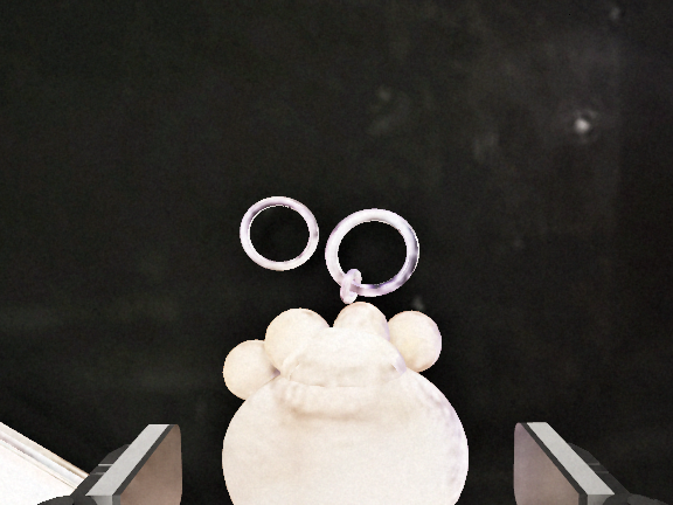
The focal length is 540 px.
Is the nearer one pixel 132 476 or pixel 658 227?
pixel 132 476

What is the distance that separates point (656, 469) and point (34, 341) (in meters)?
0.208

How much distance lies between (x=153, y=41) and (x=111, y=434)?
128 millimetres

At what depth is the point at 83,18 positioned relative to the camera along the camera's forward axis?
0.169 metres

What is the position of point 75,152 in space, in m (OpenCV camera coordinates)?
(-0.083, -0.032, 0.172)

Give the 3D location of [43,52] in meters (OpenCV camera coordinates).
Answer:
(-0.092, -0.063, 0.170)

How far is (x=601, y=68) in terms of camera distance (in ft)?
0.555

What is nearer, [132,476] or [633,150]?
[132,476]

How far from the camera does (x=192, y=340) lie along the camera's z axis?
0.177 metres

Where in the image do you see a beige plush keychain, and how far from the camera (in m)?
[358,409], 0.137 m

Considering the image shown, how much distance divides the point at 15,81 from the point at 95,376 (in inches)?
3.85

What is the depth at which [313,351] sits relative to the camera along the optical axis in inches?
5.61

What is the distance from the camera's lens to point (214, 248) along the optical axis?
17.4 cm

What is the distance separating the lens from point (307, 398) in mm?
138

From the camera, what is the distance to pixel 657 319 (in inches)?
6.89

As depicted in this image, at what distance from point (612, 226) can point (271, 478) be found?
12.8cm

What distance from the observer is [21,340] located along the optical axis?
0.177m

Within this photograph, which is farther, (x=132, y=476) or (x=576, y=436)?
(x=576, y=436)
